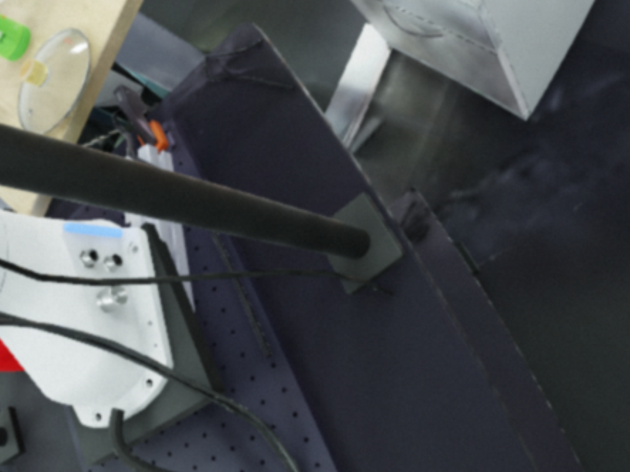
(1) How far into the scene is the spot at [293, 270], counting from the camera (metres)? Round it.
Solution: about 0.42 m
(2) From the camera, how far is the spot at [78, 196] (metres)? Round it.
Solution: about 0.27 m
(3) What's the distance to the spot at [53, 235] from the camera position (metres)? Round it.
Solution: about 0.49 m
